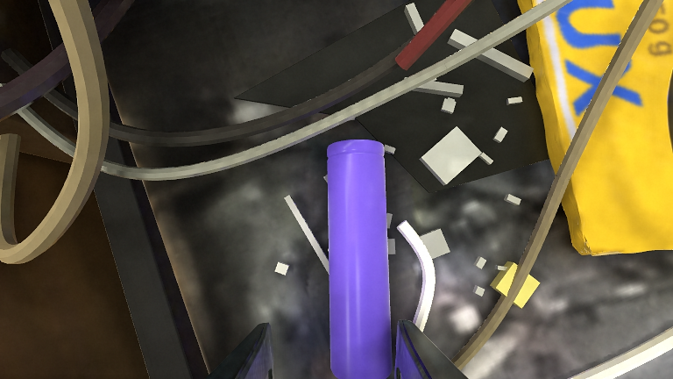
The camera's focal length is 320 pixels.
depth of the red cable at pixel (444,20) Depth: 6.7 centimetres.
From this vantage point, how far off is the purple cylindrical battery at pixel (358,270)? The camera is 8.7 centimetres from the purple cylindrical battery at pixel (358,270).
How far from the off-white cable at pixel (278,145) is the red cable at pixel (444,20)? About 4.7 centimetres apart.
